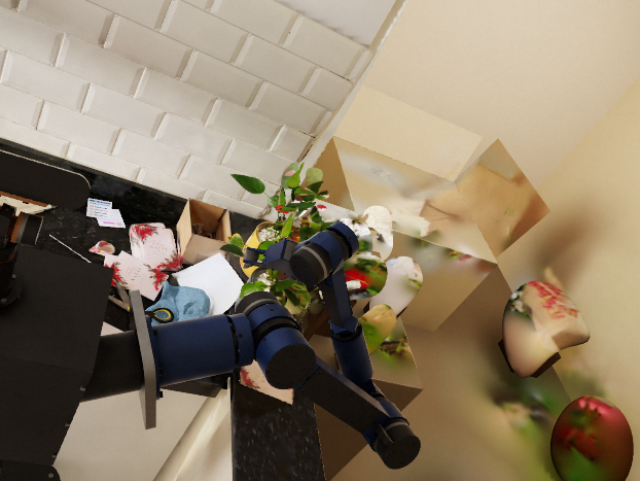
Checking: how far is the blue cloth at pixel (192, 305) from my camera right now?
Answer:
4.8 feet
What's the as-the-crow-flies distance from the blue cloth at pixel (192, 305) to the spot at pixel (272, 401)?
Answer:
1.1 feet
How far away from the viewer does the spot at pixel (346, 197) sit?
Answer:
9.9 feet
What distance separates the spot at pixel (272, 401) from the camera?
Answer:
4.4 feet
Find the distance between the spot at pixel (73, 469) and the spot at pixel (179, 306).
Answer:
2.1 feet
